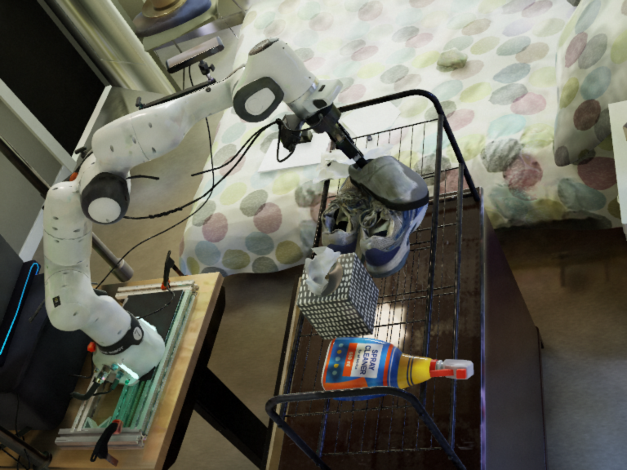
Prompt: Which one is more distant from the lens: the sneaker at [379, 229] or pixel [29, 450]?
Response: Pixel [29, 450]

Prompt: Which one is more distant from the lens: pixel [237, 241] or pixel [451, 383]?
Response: Pixel [237, 241]

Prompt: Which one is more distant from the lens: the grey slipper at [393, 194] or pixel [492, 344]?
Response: Pixel [492, 344]

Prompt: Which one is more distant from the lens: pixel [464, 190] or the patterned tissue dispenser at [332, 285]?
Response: Pixel [464, 190]

